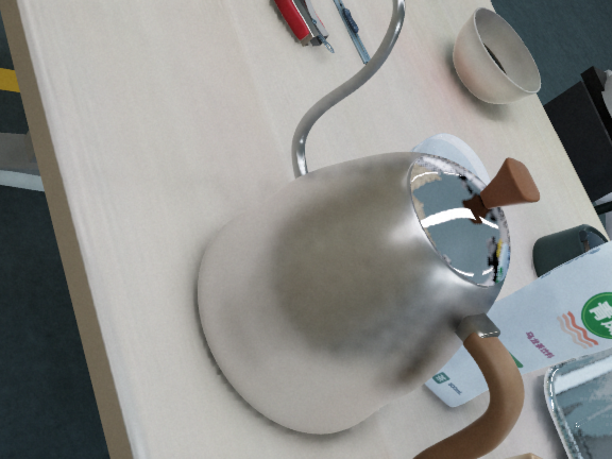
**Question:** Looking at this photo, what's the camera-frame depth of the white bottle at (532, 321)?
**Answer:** The depth is 17 in.

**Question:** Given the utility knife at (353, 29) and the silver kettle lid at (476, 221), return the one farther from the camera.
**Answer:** The utility knife lies farther out.

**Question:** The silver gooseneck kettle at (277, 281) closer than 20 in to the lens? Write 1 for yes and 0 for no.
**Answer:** 1

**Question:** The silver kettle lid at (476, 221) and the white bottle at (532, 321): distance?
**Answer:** Around 5 in.

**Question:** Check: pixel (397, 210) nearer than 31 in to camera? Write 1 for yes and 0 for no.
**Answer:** 1

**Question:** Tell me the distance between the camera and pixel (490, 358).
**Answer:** Roughly 13 in from the viewpoint.

